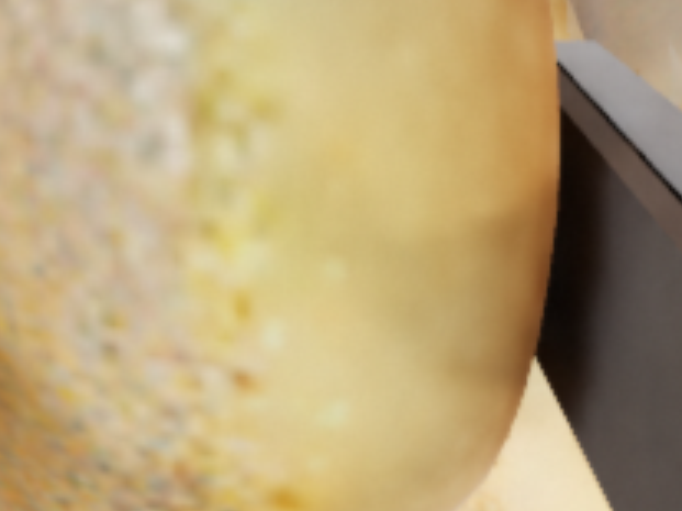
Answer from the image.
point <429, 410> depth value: 53 millimeters
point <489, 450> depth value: 59 millimeters
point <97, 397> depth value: 51 millimeters
